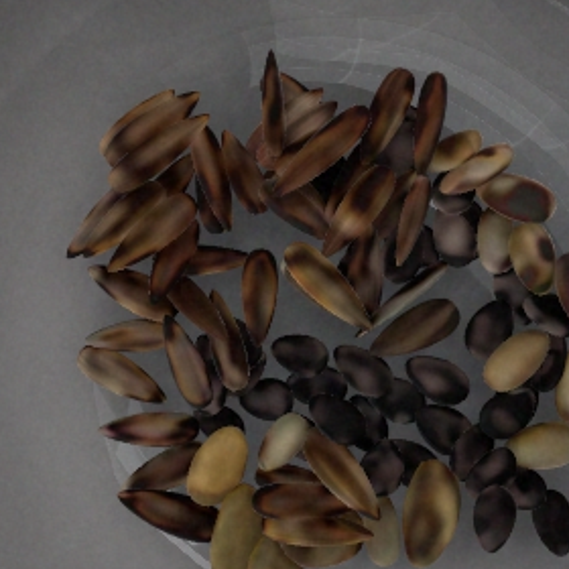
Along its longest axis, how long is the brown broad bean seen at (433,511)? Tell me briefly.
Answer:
The longest measurement of the brown broad bean seen at (433,511) is around 24 millimeters.
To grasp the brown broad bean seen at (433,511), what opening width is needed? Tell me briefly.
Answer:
The width across the brown broad bean seen at (433,511) works out to 13 millimeters.
